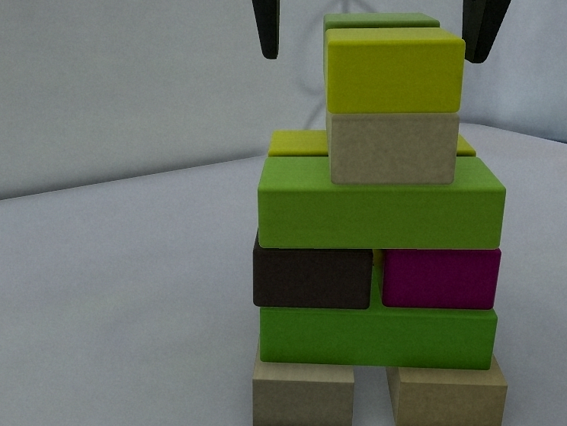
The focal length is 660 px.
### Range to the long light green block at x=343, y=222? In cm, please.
14.9

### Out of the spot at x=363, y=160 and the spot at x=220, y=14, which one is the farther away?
spot at x=220, y=14

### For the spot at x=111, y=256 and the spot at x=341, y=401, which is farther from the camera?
spot at x=111, y=256

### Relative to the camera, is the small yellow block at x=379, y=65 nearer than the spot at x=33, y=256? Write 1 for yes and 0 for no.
1

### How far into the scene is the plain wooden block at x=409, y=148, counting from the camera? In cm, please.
14.3

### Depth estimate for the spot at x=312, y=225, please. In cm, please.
15.0

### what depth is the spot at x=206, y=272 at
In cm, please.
24.6

